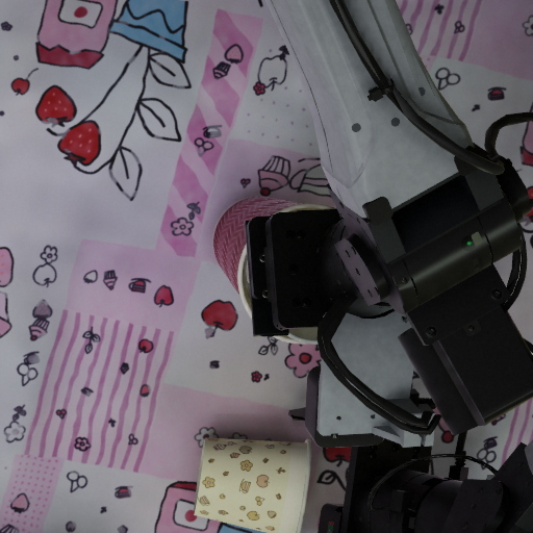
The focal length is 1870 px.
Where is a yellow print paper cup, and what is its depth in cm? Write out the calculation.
Location: (273, 478)
Edge pixels: (197, 476), (308, 488)
Size in the image = sqrt((308 - 197)**2 + (488 - 476)**2) = 112 px
Real size ~ 7.4 cm
Depth = focal length * real size / size in the image = 1870 * 7.4 / 112 = 123.6 cm
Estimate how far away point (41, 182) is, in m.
1.243
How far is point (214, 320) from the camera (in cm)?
128.7
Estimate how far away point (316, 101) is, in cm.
84.9
